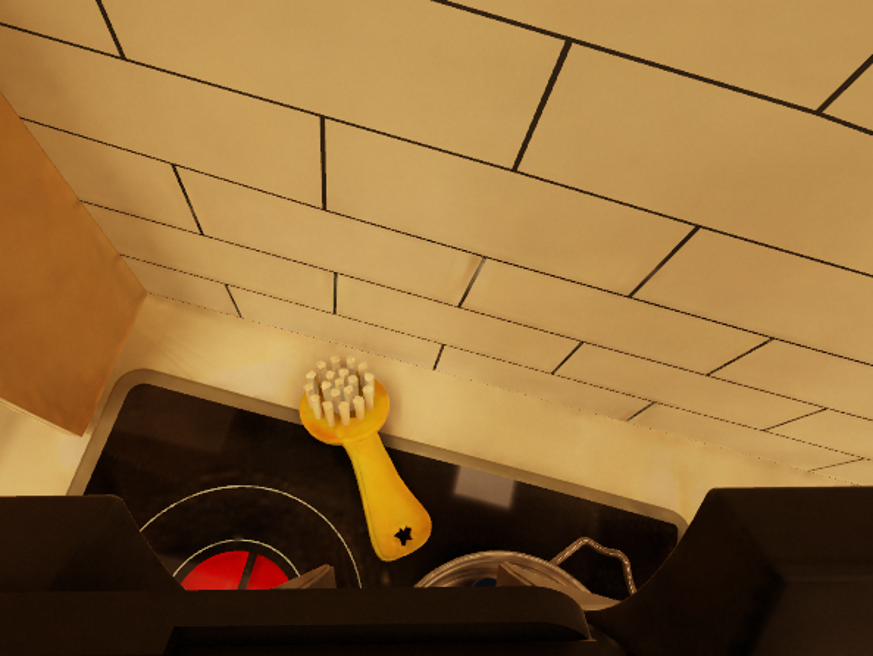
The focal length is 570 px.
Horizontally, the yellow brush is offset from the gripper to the left.
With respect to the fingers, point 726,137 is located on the right.
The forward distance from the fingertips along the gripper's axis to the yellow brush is 10.0 centimeters.
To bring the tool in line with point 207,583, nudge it left.
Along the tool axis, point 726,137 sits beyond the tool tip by 2.1 centimeters.
